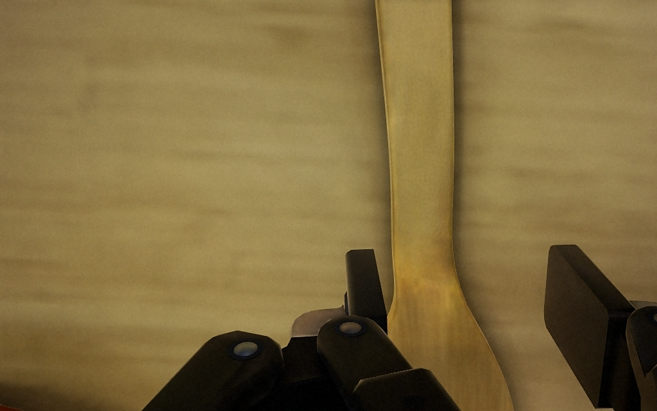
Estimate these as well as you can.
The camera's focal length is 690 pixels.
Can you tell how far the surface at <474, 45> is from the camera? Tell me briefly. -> That's 21.0 cm.
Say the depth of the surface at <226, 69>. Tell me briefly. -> Roughly 21.3 cm.
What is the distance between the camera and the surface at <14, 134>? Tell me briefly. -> 22.0 cm.
